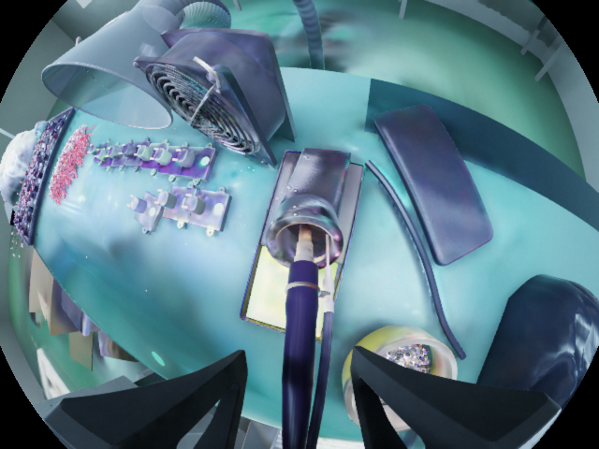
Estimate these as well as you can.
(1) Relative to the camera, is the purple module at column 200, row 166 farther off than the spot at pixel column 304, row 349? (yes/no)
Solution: yes
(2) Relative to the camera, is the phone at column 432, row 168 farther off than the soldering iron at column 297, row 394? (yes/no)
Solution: yes
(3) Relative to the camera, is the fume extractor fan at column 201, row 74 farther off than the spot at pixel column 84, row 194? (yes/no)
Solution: no
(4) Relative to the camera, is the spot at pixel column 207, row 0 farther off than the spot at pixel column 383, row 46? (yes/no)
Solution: no
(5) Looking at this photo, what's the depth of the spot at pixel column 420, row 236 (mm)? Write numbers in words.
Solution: one hundred seventy-five millimetres
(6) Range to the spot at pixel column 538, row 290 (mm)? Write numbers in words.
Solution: one hundred nineteen millimetres
